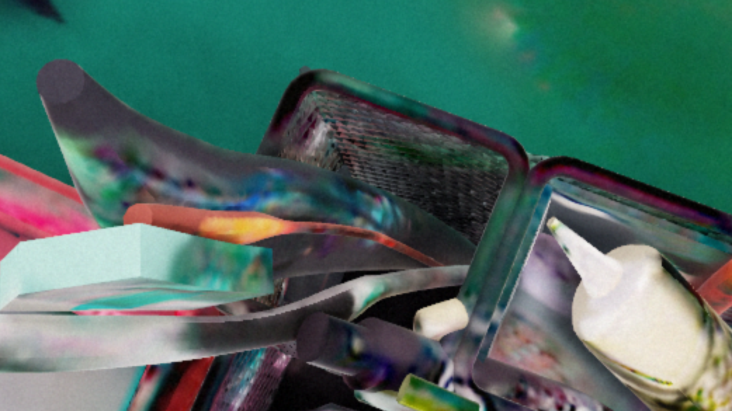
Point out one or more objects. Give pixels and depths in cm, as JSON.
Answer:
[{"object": "cream bottle", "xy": [691, 392], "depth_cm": 19.8}]

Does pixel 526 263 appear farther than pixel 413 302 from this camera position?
No

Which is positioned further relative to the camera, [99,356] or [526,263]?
[526,263]

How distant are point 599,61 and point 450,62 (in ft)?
0.130

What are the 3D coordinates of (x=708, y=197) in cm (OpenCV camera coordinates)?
(8.8, -0.2, 28.7)

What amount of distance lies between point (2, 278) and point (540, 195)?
0.092 metres

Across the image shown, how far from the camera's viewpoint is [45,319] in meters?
0.141

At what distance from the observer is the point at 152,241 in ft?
0.417

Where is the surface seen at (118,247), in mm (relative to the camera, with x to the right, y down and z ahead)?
(-27, 5, 126)

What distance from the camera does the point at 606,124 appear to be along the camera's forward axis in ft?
0.965

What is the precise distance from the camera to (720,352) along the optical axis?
198 mm

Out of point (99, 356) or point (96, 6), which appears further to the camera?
point (96, 6)

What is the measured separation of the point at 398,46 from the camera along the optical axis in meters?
0.305

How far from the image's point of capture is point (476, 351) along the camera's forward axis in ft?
0.613

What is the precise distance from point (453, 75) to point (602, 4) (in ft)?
0.146

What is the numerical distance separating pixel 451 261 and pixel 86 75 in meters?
0.125

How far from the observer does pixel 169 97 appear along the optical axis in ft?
1.009

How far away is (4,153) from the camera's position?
0.308m
